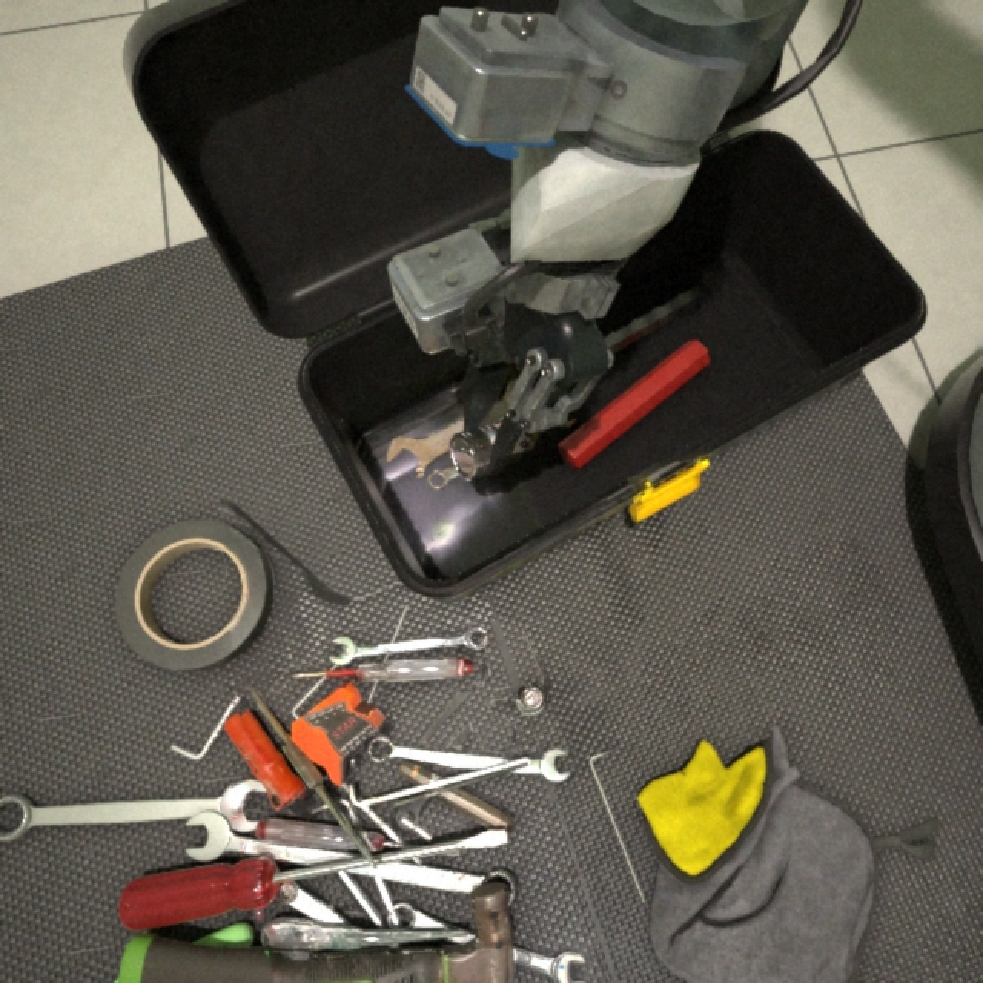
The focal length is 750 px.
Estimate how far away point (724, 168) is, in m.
0.543
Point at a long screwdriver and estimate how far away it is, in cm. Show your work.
Position in the image: (160, 900)
Opposite edges: (118, 907), (368, 862)
Span in pixels = √((368 - 118)² + (907 - 862)²) = 254 px
Actual span ≈ 15.7 cm
Distance from the camera = focal length · actual span / span in pixels = 750 · 15.7 / 254 = 46.4 cm
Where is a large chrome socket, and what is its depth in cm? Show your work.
Position in the image: (479, 441)
Opposite edges: (463, 478), (476, 427)
Span in pixels = √((476 - 463)² + (478 - 427)²) = 53 px
Actual span ≈ 3.3 cm
Distance from the camera = focal length · actual span / span in pixels = 750 · 3.3 / 53 = 46.7 cm
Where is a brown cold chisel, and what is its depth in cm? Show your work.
Position in the image: (450, 799)
Opposite edges: (447, 792), (513, 830)
Span in pixels = √((513 - 447)² + (830 - 792)²) = 76 px
Actual span ≈ 5.1 cm
Distance from the camera = focal length · actual span / span in pixels = 750 · 5.1 / 76 = 50.3 cm
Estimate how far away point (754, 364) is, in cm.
61.0
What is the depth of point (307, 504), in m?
0.581
